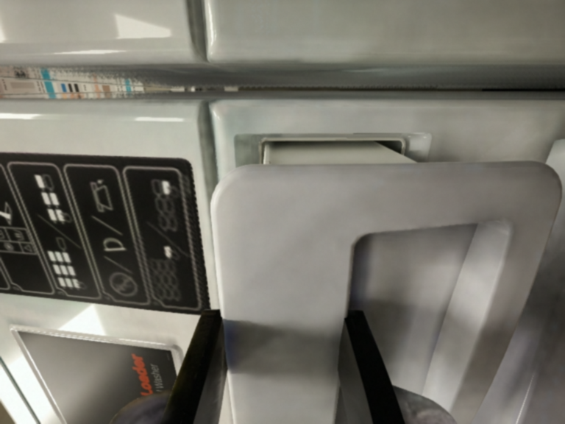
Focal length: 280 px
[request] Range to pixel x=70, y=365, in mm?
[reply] About 234mm.
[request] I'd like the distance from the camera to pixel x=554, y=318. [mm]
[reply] It's 119mm away.
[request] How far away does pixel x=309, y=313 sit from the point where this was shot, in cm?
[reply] It's 8.1cm away.
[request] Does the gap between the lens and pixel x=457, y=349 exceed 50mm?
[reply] yes
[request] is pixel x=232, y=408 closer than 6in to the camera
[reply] yes
